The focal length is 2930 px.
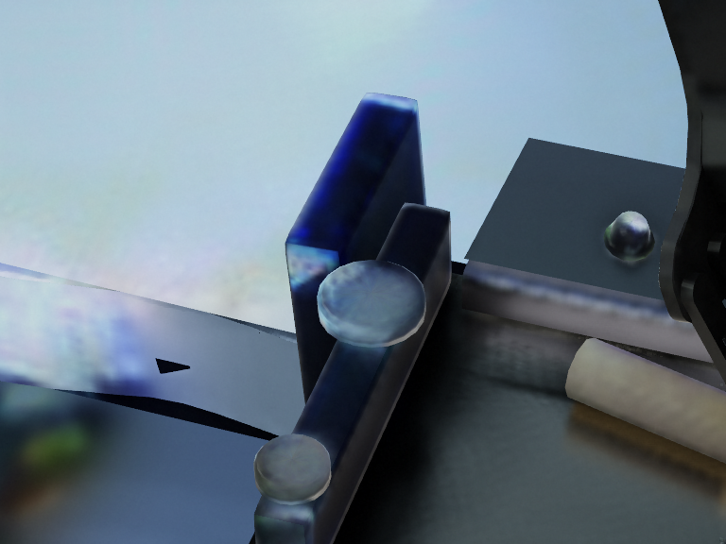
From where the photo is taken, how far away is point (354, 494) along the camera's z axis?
0.570 m

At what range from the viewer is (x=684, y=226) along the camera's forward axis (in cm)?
49.2

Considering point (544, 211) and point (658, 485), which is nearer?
point (658, 485)

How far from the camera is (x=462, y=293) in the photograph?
604 mm

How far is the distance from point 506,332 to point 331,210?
4.4cm

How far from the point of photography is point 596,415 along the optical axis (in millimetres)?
586

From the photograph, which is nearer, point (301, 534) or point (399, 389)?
point (301, 534)

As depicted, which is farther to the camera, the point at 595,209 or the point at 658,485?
the point at 595,209

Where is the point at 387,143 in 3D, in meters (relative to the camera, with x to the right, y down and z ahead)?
(0.005, -0.027, 0.615)

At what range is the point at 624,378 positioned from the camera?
1.890ft

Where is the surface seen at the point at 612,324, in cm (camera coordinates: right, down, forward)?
(5.1, 1.1, 59.6)

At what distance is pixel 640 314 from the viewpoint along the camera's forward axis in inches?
23.32

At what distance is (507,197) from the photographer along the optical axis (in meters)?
0.616

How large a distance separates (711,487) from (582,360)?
0.117 ft

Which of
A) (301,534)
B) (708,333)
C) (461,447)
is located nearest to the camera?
(708,333)

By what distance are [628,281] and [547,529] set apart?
0.060m

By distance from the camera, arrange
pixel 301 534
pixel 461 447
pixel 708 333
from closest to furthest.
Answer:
pixel 708 333 < pixel 301 534 < pixel 461 447

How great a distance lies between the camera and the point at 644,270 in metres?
0.599

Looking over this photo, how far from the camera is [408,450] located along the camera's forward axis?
22.85 inches

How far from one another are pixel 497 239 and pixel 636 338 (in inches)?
1.41

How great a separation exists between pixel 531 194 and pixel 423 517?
3.30 inches

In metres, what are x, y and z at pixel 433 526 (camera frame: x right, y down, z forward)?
(0.014, 0.049, 0.566)

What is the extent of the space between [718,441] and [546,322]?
0.051m
